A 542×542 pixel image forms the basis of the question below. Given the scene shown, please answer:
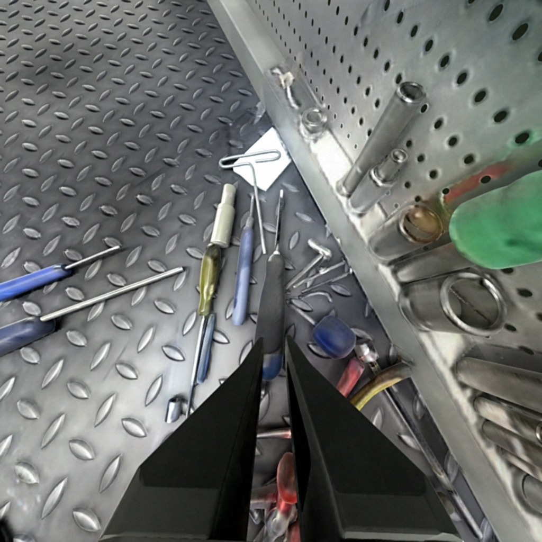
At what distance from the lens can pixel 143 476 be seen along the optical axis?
1.27 inches

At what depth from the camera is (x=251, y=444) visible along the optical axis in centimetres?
7.1

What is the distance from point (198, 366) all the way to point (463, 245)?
0.669ft

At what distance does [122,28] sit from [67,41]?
0.10 m

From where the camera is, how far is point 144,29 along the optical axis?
0.30m

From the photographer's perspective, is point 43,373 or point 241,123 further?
point 241,123

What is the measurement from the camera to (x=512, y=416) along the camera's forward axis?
0.10 m

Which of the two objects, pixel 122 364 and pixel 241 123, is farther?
pixel 241 123

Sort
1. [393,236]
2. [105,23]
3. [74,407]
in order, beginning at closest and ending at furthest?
[393,236], [74,407], [105,23]

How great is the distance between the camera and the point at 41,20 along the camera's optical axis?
30.7cm

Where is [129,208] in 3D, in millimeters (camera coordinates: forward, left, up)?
(209, 183, 80)

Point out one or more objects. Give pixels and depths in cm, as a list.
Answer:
- large steel socket (428,312): 11.3 cm
- blue stubby screwdriver (333,331): 13.9 cm
- white paper sheet (263,177): 21.4 cm
- dark grey handled screwdriver (277,264): 16.4 cm

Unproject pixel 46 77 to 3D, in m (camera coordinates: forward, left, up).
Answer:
(0.269, 0.372, 0.321)

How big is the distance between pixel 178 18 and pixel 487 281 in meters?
0.62

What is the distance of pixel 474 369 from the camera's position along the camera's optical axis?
11.6 cm

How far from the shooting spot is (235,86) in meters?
0.26

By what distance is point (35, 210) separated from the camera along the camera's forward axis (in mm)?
208

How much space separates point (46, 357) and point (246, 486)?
24.0cm
